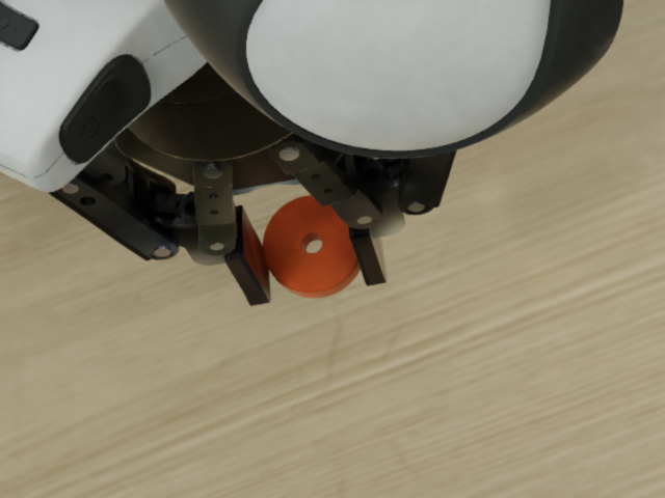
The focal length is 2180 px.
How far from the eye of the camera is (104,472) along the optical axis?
874 mm

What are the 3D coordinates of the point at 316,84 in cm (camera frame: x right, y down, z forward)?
(-0.3, -3.5, 45.9)

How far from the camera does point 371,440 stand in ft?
2.834

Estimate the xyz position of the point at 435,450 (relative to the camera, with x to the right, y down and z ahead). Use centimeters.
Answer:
(4.1, 8.0, 86.0)

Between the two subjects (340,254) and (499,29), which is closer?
(499,29)

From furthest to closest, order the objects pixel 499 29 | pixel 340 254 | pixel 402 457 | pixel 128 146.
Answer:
pixel 402 457 > pixel 340 254 > pixel 128 146 > pixel 499 29

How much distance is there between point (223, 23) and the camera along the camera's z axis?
17.99 inches

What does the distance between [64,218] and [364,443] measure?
0.156 m

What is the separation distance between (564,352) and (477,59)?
16.60 inches

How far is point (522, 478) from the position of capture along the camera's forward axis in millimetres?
854

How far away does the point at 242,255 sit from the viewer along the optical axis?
0.744 m

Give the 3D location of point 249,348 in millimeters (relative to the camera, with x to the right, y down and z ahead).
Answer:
(-33, 40, 877)

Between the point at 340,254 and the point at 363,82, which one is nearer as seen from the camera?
the point at 363,82

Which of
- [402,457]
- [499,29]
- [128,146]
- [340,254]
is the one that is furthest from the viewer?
[402,457]

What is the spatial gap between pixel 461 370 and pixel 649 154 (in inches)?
4.54

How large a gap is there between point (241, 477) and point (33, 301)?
11.4 centimetres

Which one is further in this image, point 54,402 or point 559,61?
point 54,402

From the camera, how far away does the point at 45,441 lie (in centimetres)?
88.0

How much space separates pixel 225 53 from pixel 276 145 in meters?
0.214

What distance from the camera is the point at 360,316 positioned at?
87.4 centimetres

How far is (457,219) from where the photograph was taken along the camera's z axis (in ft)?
2.879

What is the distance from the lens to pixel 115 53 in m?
0.572

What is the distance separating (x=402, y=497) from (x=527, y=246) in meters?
0.112
